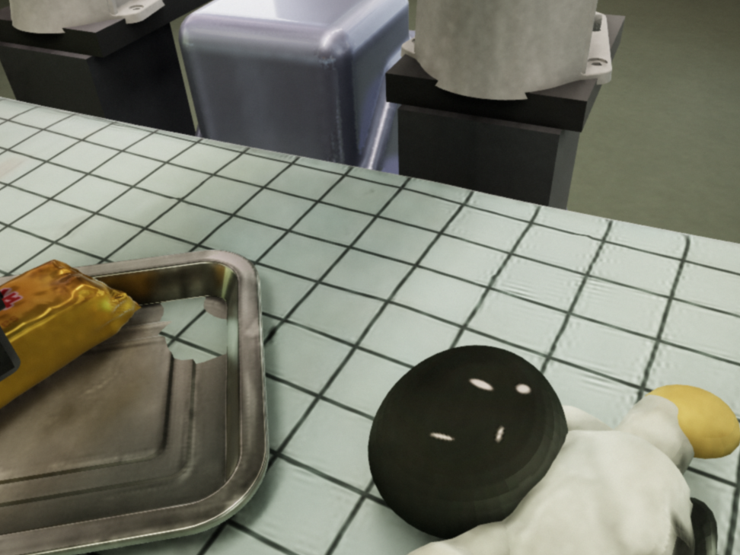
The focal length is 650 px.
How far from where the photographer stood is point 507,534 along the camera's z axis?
21.3 centimetres

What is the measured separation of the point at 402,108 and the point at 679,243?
0.264 meters

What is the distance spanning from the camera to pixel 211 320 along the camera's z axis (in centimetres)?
36.6

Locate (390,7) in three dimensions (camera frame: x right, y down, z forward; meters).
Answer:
(0.023, -0.300, 0.725)

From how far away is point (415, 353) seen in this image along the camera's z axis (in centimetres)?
34.1

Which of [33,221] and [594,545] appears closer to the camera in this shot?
[594,545]

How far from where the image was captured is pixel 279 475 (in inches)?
11.46

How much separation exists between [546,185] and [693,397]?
33.1cm

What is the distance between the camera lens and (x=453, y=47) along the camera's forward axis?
1.725 ft

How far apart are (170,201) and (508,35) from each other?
0.285m

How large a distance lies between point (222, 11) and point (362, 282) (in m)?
0.450

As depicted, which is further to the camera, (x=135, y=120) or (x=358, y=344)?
(x=135, y=120)

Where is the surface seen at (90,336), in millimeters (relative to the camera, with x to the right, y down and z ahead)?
(-145, 30, 335)

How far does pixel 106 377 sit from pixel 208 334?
56mm

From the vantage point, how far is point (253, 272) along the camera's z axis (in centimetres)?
36.8

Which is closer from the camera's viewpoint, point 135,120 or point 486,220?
point 486,220

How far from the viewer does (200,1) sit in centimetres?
81.1

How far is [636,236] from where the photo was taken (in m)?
0.412

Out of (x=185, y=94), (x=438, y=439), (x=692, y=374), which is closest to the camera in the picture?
(x=438, y=439)

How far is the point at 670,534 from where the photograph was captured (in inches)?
8.09

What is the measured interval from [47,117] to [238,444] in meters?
0.433

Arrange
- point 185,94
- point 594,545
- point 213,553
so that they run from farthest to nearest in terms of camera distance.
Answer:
point 185,94
point 213,553
point 594,545

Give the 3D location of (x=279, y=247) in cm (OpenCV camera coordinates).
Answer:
(-5.8, -1.9, 41.6)
